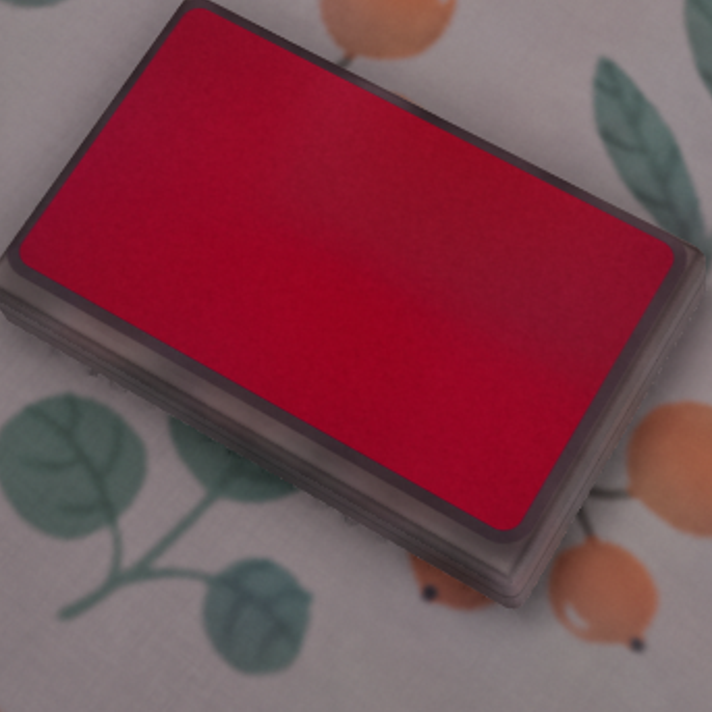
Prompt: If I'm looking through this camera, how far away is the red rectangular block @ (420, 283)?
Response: 38.2 cm.

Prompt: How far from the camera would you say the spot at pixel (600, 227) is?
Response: 38.6 cm.

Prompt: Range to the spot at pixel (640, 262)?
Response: 38.3 cm.

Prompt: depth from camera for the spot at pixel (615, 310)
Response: 37.9 cm.

